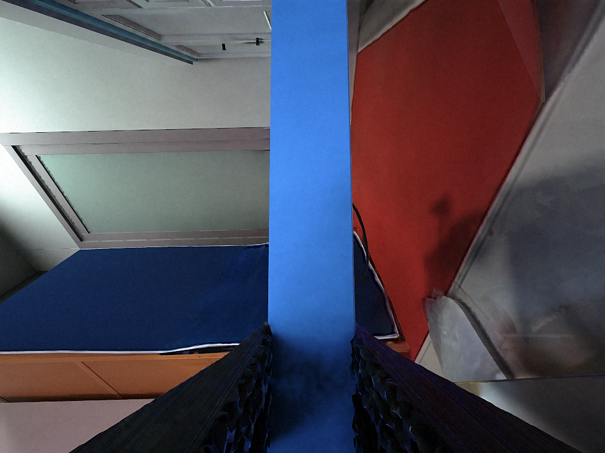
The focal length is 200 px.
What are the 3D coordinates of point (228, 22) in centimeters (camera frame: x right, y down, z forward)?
(-21.1, -58.2, 58.0)

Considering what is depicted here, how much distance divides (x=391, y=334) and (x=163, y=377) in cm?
73.9

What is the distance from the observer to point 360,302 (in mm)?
692

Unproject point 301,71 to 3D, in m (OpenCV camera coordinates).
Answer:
(-0.001, -0.055, 0.072)

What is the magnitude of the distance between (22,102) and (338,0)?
1.924 meters

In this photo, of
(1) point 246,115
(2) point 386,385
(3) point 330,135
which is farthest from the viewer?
(1) point 246,115

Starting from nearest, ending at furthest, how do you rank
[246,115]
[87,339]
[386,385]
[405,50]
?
[386,385] < [405,50] < [87,339] < [246,115]

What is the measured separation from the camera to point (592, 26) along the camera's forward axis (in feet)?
0.681

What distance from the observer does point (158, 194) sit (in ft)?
4.608

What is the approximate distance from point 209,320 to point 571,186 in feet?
2.685

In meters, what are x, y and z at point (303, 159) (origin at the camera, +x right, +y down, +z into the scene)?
(0.000, -0.023, 0.069)

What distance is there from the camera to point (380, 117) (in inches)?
29.42

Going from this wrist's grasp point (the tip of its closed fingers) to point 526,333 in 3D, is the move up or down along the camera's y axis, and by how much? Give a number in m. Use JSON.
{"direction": "down", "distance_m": 0.102}

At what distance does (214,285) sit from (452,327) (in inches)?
29.06

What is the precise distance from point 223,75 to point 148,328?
1174 millimetres

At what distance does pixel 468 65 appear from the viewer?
0.354 meters

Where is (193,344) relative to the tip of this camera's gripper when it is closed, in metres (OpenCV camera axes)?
(-0.319, 0.300, 0.509)

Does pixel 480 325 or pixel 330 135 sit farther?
pixel 480 325

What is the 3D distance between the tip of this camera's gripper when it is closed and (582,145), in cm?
34.8

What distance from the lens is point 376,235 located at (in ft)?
2.662

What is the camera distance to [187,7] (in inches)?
18.02

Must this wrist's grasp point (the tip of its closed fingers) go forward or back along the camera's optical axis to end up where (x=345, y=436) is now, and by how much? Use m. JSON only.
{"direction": "back", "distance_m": 0.023}

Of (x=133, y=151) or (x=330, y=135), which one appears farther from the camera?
(x=133, y=151)

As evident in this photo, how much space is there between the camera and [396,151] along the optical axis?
0.630 m

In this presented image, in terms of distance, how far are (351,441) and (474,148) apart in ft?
1.461

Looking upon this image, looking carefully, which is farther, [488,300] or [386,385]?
[488,300]

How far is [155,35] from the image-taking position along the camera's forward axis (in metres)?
0.657
